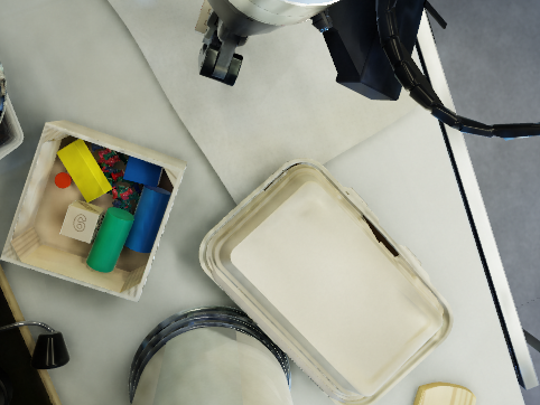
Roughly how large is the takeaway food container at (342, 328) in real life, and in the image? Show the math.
Real size ≈ 24.5 cm
Edge pixels: (247, 196), (409, 371)
Apparent size = √((409 - 247)² + (371 - 196)²) = 238 px
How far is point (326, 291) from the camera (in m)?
0.507
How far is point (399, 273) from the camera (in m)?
0.511
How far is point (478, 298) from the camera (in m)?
0.596
